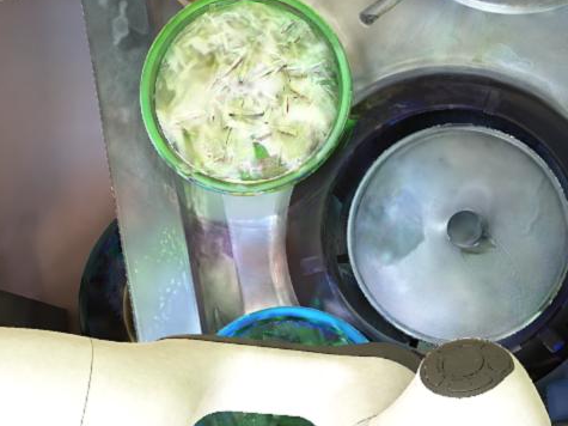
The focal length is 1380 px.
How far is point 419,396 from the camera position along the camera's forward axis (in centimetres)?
104.4

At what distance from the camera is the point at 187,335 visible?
43.72 inches

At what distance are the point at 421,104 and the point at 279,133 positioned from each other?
0.186 m

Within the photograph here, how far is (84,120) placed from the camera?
241.8cm

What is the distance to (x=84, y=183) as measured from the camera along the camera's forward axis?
2.403 m

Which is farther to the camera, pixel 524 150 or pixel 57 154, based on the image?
pixel 57 154

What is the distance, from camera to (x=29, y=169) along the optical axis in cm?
241.3

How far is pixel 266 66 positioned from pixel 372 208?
7.79 inches

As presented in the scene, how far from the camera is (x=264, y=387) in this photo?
1.127 metres

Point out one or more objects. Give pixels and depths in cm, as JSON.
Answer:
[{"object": "metal pot lid", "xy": [432, 220], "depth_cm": 150.2}, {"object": "green basin", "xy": [175, 159], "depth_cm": 154.1}]

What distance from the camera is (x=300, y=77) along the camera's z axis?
1.538 m

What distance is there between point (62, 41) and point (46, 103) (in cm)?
11.5

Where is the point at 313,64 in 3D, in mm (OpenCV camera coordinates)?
(34, -167, 1544)

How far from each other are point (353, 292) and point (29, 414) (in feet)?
2.408

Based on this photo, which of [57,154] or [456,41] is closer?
[456,41]

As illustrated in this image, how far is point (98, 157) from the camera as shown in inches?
94.78

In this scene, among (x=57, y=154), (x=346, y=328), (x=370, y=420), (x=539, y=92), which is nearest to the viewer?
(x=370, y=420)

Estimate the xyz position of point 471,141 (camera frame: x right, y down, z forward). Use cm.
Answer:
(21.0, -7.9, 153.3)
